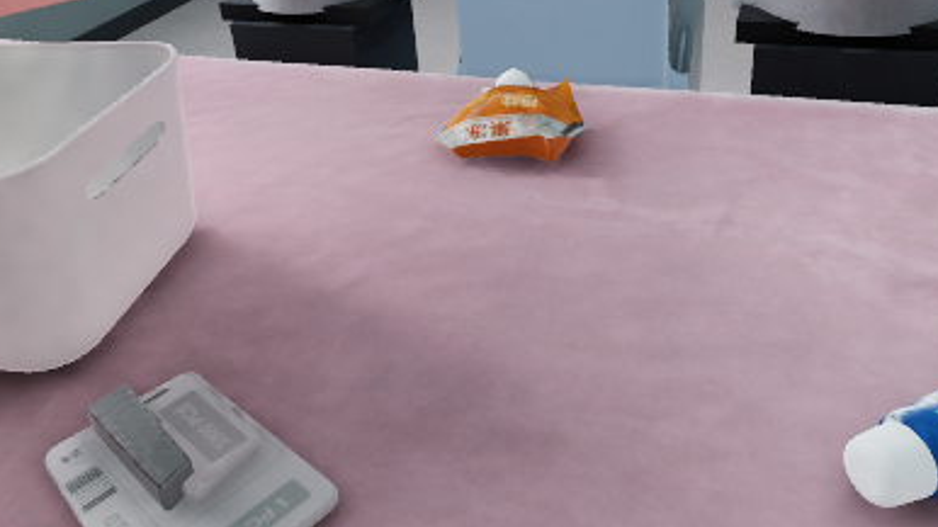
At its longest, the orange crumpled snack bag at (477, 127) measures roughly 9 centimetres.
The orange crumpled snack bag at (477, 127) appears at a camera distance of 55 centimetres.
